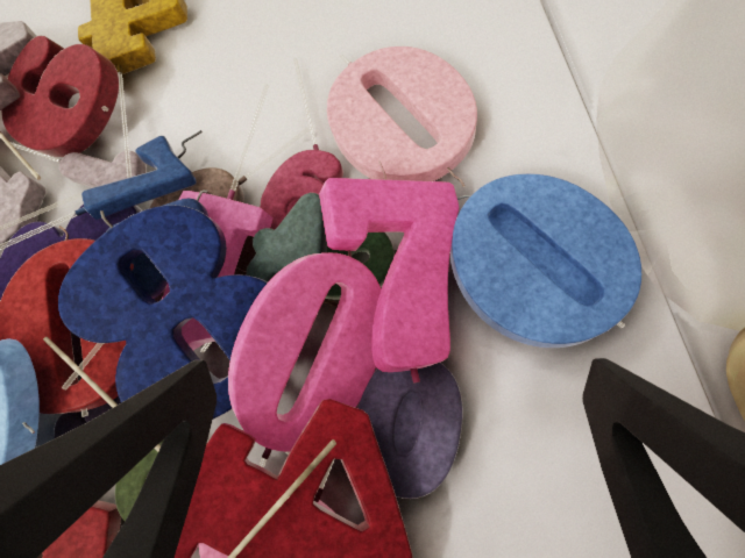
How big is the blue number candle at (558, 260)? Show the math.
Real span ~ 7.0 cm
Edge pixels: (450, 260), (639, 260)
Span in pixels = 639 - 450 = 189 px
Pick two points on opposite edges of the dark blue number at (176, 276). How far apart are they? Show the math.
Real span ~ 6.0 cm
Edge pixels: (88, 341), (225, 241)
Span in pixels = sqrt((225 - 88)**2 + (341 - 241)**2) = 170 px
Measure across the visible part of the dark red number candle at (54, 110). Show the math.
Real span ~ 5.8 cm
Edge pixels: (40, 152), (78, 44)
Span in pixels = sqrt((78 - 40)**2 + (152 - 44)**2) = 114 px
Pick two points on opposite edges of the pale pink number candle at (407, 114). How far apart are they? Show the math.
Real span ~ 7.0 cm
Edge pixels: (327, 107), (477, 120)
Span in pixels = sqrt((477 - 327)**2 + (120 - 107)**2) = 151 px
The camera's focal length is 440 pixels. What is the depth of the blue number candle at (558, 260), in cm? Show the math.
Depth = focal length * real span / span in pixels = 440 * 7.0 / 189 = 16.3 cm
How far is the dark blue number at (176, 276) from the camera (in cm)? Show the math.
Depth = focal length * real span / span in pixels = 440 * 6.0 / 170 = 15.5 cm
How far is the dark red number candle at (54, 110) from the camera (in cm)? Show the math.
Depth = focal length * real span / span in pixels = 440 * 5.8 / 114 = 22.4 cm
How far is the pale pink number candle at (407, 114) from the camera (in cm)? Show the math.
Depth = focal length * real span / span in pixels = 440 * 7.0 / 151 = 20.4 cm
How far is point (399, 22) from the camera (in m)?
0.23
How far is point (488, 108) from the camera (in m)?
0.21
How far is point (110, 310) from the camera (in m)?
0.16
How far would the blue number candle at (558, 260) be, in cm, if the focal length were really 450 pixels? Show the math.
Depth = focal length * real span / span in pixels = 450 * 7.0 / 189 = 16.7 cm
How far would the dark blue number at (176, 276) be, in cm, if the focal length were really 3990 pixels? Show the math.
Depth = focal length * real span / span in pixels = 3990 * 6.0 / 170 = 140.8 cm
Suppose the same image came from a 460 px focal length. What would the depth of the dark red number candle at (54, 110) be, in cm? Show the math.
Depth = focal length * real span / span in pixels = 460 * 5.8 / 114 = 23.4 cm
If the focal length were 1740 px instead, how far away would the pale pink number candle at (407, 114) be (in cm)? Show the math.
Depth = focal length * real span / span in pixels = 1740 * 7.0 / 151 = 80.7 cm
